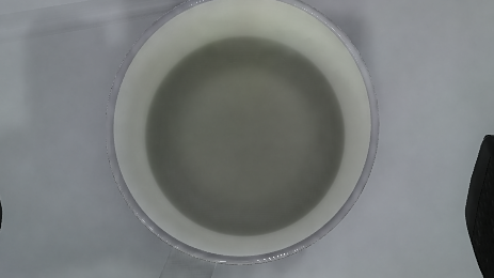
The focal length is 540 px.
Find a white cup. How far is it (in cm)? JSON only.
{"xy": [286, 159], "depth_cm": 24.4}
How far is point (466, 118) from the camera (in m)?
0.25
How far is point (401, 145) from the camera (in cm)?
25.1
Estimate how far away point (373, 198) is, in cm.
24.8
